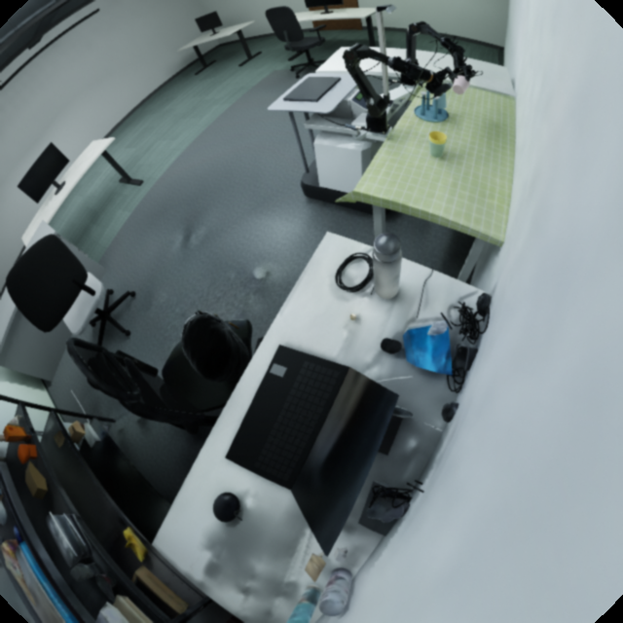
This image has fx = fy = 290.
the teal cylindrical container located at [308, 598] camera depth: 522 mm.
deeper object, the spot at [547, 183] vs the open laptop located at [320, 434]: The open laptop located at [320, 434].
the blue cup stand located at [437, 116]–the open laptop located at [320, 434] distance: 1538 mm.
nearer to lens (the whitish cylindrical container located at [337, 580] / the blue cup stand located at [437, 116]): The whitish cylindrical container.
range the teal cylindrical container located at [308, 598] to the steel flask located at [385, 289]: 935 mm.
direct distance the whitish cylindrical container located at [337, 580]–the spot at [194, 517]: 514 mm.
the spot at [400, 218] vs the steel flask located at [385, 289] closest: The steel flask located at [385, 289].
